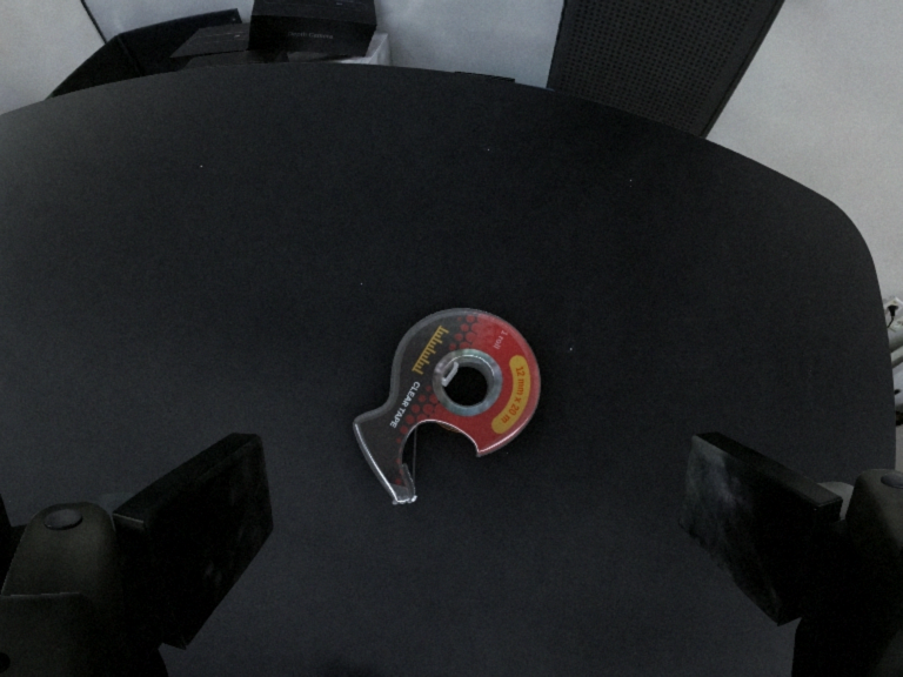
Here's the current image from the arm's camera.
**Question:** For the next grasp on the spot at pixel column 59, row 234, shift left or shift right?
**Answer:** Left

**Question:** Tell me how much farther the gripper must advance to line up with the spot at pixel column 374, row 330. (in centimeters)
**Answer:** 11.8 cm

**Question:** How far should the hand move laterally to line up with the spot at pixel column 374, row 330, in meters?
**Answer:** Left 0.045 m

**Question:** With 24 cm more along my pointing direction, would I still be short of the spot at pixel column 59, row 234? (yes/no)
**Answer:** No

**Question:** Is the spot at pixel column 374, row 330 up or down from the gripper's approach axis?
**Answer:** Up

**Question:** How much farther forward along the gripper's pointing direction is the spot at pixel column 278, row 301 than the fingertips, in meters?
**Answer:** 0.125 m

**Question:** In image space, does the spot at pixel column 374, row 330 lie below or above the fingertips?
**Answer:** Above

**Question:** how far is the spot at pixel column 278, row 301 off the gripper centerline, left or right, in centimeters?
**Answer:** Left 10.0 cm

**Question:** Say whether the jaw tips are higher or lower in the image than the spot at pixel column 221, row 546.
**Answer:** Higher

